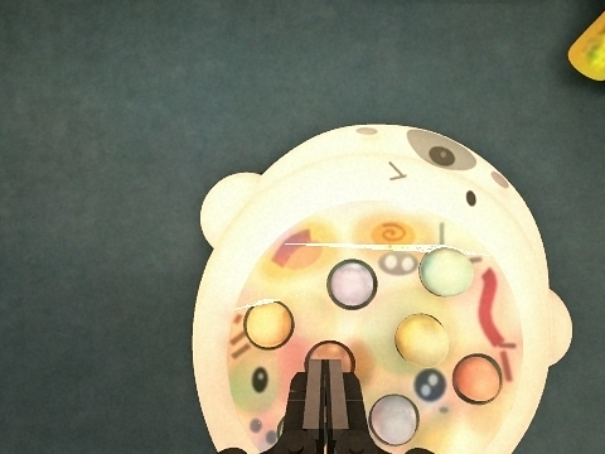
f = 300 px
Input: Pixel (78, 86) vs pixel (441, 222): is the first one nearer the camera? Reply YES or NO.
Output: NO
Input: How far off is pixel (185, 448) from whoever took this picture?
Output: 7.9 in
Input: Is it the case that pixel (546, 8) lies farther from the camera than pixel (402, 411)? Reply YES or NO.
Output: YES
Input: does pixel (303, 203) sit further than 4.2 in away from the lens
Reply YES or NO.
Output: YES
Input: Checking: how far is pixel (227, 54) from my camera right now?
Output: 7.9 in
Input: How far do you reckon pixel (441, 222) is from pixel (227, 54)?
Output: 6.8 in
